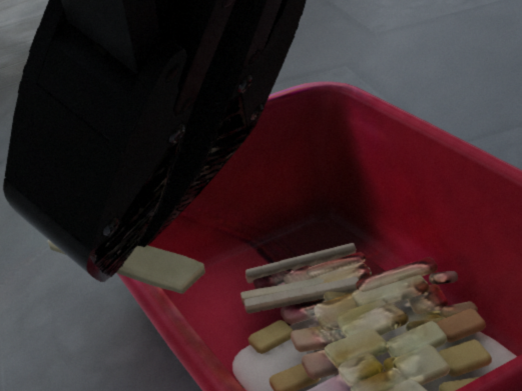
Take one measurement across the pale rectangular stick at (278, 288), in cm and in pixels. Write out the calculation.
True span ≈ 3.1 cm
Opposite edges: (241, 298), (317, 278)
Span in the image = √((317 - 241)² + (298 - 278)²) = 79 px
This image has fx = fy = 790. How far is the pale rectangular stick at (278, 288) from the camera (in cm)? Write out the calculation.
Distance = focal length × true span / span in the image = 790 × 3.1 / 79 = 31.0 cm
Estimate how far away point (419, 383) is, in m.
0.241
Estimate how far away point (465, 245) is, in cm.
29.6
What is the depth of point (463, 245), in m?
0.297
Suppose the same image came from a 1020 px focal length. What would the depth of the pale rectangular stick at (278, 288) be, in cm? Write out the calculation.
Distance = focal length × true span / span in the image = 1020 × 3.1 / 79 = 40.0 cm
